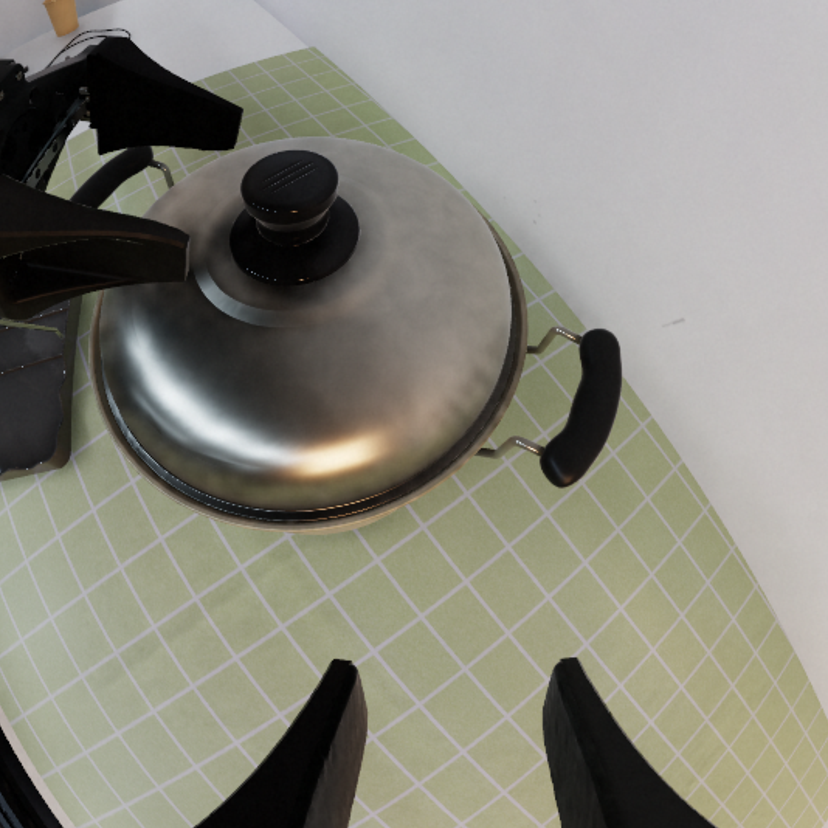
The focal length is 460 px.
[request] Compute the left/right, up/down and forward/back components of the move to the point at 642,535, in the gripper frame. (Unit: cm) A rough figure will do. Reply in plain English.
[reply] The hand-frame displacement from the fingertips to the point at 642,535 is 15 centimetres to the right, 12 centimetres down and 22 centimetres forward.
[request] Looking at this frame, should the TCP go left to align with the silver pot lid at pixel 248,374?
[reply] yes
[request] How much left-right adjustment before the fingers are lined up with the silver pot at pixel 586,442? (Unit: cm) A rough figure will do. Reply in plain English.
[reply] The side offset from the fingertips to the silver pot at pixel 586,442 works out to 5 centimetres to the right.
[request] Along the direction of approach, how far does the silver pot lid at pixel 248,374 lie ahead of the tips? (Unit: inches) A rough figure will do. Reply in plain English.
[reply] In the gripper's forward direction, the gap from the tips to the silver pot lid at pixel 248,374 measures 3 inches.
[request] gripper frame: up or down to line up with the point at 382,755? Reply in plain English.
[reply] For pointing at the point at 382,755, the required vertical shift in the gripper's frame is down.
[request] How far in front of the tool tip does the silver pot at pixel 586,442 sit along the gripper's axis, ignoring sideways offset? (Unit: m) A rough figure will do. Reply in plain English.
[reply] The forward distance from the fingertips along the gripper's axis to the silver pot at pixel 586,442 is 0.10 metres.
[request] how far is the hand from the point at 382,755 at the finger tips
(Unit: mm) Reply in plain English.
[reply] The distance separating the point at 382,755 from the fingertips is 227 millimetres.
